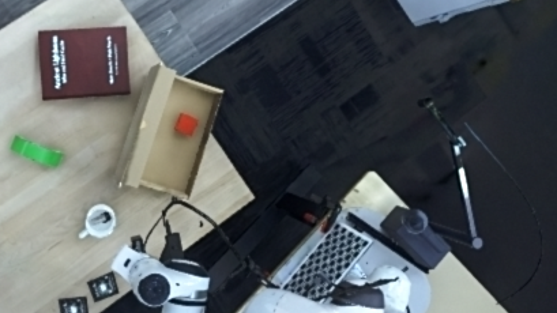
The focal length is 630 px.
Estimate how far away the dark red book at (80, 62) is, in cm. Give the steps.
Physical span: about 24.3 cm
Edge pixels: (39, 65), (127, 60)
Span in the image = sqrt((127 - 39)^2 + (65 - 60)^2) = 88 px
Depth = focal length * physical span / span in the image = 630 * 24.3 / 88 = 174.0 cm
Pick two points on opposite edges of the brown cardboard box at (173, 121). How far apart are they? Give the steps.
Physical span: about 32.1 cm
Edge pixels: (151, 188), (187, 79)
Span in the image = sqrt((187 - 151)^2 + (188 - 79)^2) = 115 px
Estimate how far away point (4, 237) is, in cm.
173.8
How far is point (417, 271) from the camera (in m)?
2.041
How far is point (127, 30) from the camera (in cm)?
183.6
